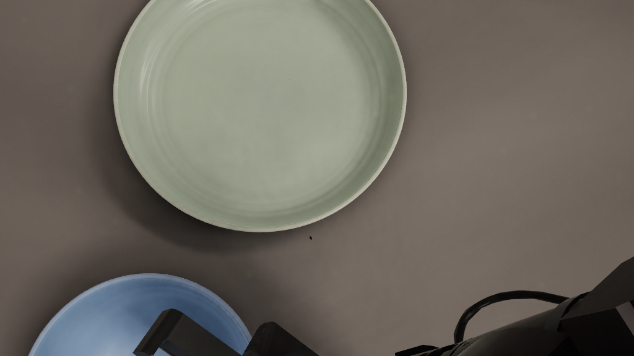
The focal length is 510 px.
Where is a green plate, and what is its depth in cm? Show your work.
Pixel: (313, 112)
Edge pixels: (115, 116), (404, 116)
Size in pixels = 404 − 115 = 289 px
Actual size ≈ 19.7 cm
Depth = focal length × actual size / size in pixels = 510 × 19.7 / 289 = 34.8 cm
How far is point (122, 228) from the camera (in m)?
0.351
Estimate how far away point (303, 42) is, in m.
0.376
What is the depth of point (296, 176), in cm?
35.8
